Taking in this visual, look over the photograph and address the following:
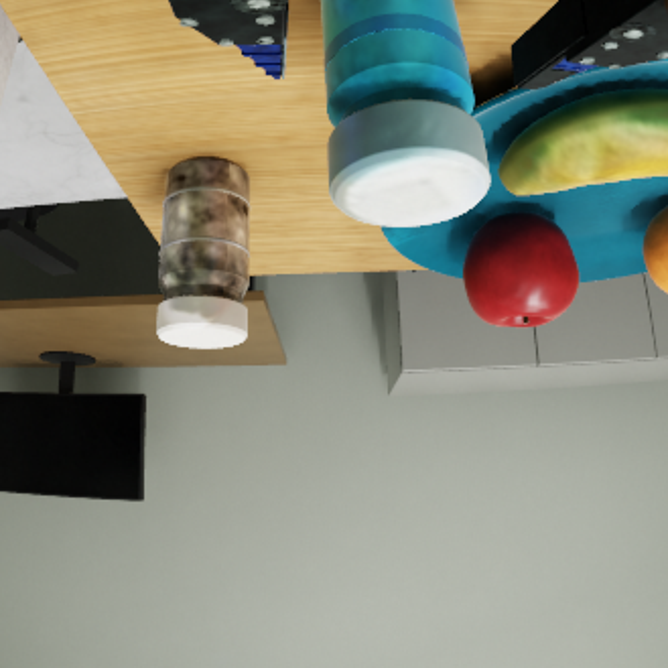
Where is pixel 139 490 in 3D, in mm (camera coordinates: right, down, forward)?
(-609, 500, 1850)

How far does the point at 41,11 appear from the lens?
17.9 cm

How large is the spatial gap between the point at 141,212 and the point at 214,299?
0.361 ft

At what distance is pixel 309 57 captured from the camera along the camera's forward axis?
22.1cm

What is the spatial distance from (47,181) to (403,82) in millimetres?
538

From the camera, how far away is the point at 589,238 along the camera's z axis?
394 mm

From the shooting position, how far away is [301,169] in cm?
30.7

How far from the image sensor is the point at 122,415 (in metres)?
1.909

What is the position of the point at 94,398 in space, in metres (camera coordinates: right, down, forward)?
(-0.783, 0.219, 1.921)

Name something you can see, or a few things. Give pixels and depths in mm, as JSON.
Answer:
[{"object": "spice jar", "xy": [222, 228], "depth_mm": 280}, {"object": "yellow banana", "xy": [573, 145], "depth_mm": 227}, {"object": "red apple", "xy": [532, 281], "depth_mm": 326}]

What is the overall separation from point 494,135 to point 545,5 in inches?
3.20

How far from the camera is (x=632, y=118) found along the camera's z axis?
0.213 m

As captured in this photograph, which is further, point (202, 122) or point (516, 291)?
point (516, 291)

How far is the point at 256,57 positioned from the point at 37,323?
164.0cm

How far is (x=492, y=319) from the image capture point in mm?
354

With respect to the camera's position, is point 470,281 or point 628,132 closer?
point 628,132

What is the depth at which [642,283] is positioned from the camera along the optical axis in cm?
178.0

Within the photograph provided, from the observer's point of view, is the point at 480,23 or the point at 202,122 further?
the point at 202,122
